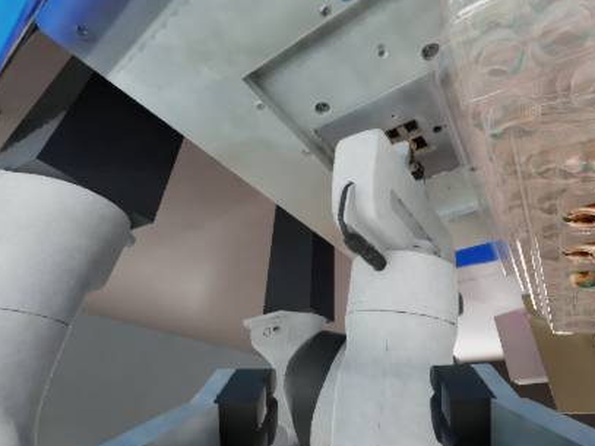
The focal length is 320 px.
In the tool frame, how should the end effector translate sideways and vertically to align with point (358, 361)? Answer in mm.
right: 5 millimeters, down: 58 millimeters
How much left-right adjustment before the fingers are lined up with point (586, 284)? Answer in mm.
right: 140 millimeters
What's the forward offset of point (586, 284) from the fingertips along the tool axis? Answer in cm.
roughly 10.6 centimeters
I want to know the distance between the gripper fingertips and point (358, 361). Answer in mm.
roughly 141 millimeters
